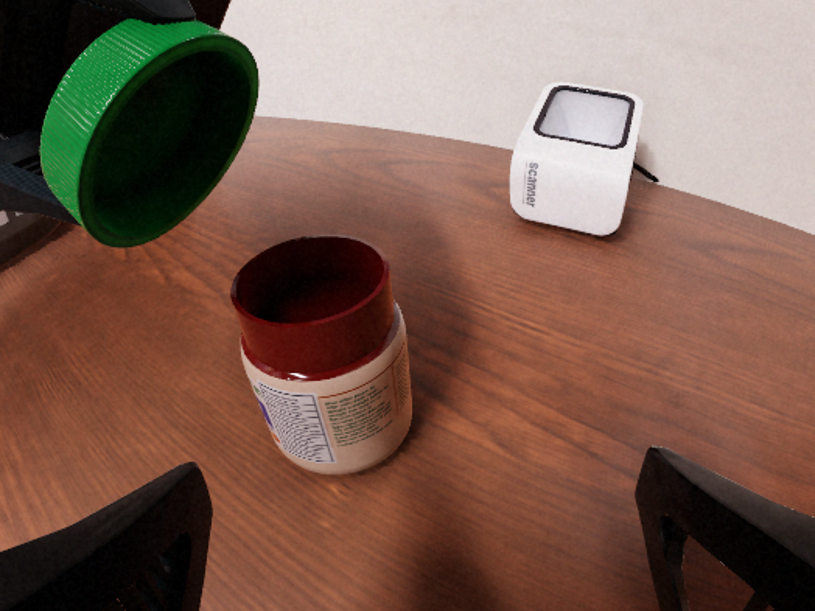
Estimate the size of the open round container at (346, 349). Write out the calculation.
Physical size ≈ 10.0 cm
Edge pixels: (297, 237), (356, 472)
Apparent size = sqrt((356 - 297)^2 + (472 - 237)^2) = 242 px
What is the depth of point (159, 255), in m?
0.359
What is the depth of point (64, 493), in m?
0.185
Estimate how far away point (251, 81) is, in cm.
12.8
